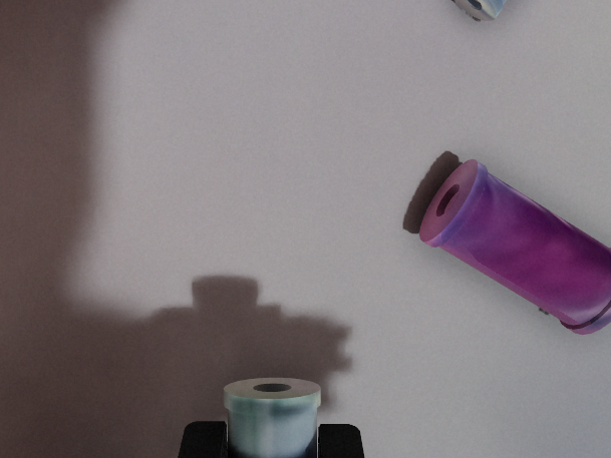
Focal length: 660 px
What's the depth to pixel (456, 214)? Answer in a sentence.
The camera is 16.6 cm from pixel (456, 214).
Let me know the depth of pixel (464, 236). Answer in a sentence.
That's 17.0 cm.
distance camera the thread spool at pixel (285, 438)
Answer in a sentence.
The depth is 12.1 cm.
